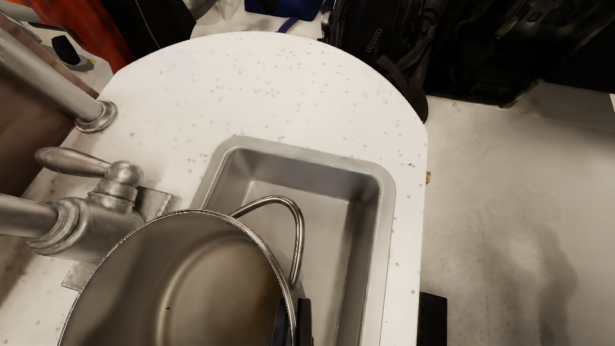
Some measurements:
Query: What is the faucet at pixel (25,214)'s position relative to the fingertips, in the tool frame?
Result: left 14.5 centimeters, up 4.8 centimeters, forward 1.6 centimeters
Query: Still short of the tap lever at pixel (65,159) after the jaws advance 12 centimeters straight ahead? Answer yes or no.
Result: no
Query: If the end effector should aim straight at the tap lever at pixel (65,159), what in-plane move is needed?
Result: left 17.8 centimeters, up 6.9 centimeters
